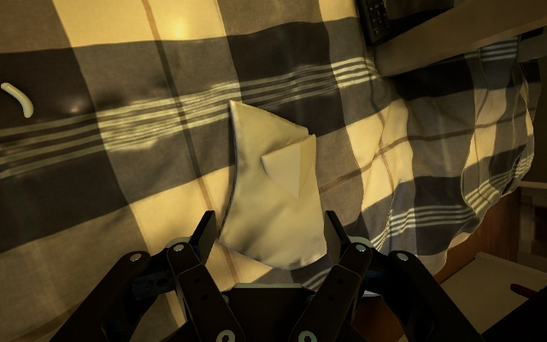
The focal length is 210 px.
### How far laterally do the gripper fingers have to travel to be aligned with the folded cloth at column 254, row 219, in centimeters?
2 left

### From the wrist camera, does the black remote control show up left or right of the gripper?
right

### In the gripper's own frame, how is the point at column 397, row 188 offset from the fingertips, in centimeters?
24 right; 8 down; 22 forward

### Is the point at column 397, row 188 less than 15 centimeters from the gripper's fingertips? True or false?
False

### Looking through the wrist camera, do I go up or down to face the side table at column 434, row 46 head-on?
up

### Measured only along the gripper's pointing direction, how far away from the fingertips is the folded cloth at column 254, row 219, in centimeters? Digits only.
7

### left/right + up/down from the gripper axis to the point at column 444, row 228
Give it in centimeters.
34 right; 16 down

